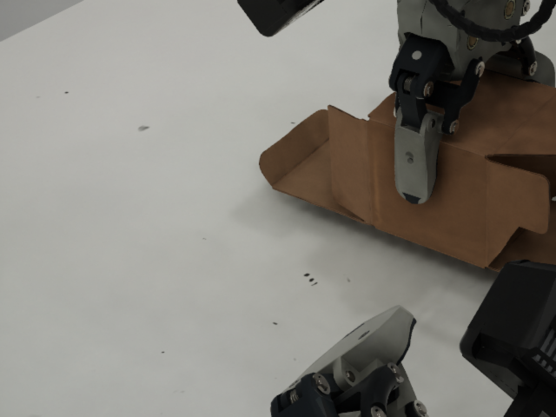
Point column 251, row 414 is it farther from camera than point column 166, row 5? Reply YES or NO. NO
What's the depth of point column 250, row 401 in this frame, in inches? 28.8
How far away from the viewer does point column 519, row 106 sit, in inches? 30.1
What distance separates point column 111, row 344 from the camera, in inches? 30.6
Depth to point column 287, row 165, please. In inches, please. 34.1
